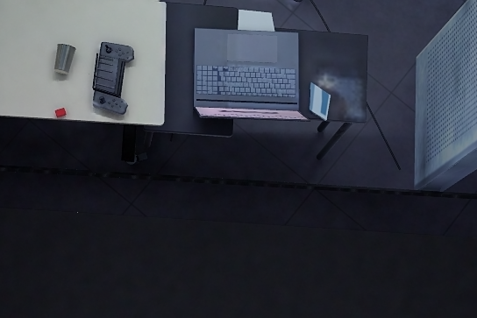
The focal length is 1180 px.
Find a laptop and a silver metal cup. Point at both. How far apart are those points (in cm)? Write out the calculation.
Laptop: at (238, 67), depth ≈ 395.6 cm
Silver metal cup: at (63, 51), depth ≈ 369.8 cm
Difference across the image ≈ 55.4 cm
Depth difference = 395.6 - 369.8 = 25.8 cm
Straight-line distance = sqrt(difference across the image^2 + depth difference^2) = sqrt(55.4^2 + 25.8^2) = 61.1 cm
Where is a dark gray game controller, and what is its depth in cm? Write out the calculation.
Pixel: (109, 74)
Opposite edges: (107, 112), (116, 43)
Size in pixels = sqrt((116 - 107)^2 + (112 - 43)^2) = 70 px
True size ≈ 22.4 cm
Distance from the camera = focal length * true size / size in pixels = 1180 * 22.4 / 70 = 377.6 cm
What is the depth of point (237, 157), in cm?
455.3
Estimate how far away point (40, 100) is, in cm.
371.8
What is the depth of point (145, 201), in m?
4.482
